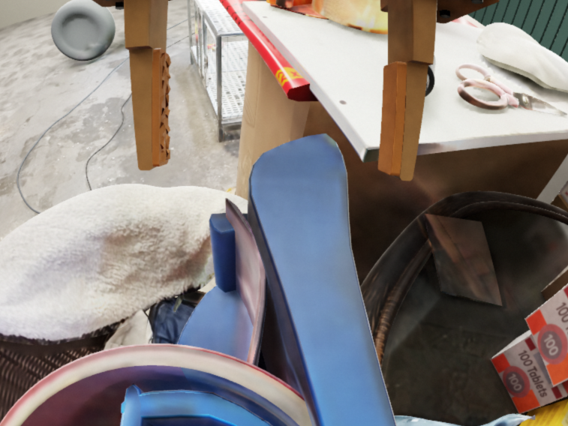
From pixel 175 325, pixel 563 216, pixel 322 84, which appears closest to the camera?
pixel 322 84

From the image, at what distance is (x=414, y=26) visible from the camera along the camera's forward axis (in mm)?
90

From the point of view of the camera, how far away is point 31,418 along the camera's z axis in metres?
0.057

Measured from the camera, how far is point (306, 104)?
575 millimetres

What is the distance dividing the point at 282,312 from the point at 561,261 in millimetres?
689

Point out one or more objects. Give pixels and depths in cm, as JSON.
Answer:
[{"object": "white package", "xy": [515, 55], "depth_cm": 39.2}, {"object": "long red printed packaging", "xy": [297, 85], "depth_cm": 30.5}, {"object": "white towel", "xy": [95, 242], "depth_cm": 44.9}, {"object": "blue tape dispenser", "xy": [274, 349], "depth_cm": 9.7}]

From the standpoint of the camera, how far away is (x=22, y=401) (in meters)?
0.058

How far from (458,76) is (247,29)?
25.2 cm

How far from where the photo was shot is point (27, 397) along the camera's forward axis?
5.9 centimetres

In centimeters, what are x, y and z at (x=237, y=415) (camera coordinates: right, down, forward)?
(-1.0, 4.5, 7.1)

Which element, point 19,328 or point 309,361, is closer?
point 309,361

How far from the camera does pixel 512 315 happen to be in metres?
0.450

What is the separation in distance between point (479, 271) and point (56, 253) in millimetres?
606

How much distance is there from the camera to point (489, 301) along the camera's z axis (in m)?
0.455

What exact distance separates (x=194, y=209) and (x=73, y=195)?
1344 millimetres

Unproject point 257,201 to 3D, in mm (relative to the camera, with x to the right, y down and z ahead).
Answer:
(-7, -3, 95)

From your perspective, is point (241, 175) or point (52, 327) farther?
point (241, 175)

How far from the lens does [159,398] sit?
2.81 inches
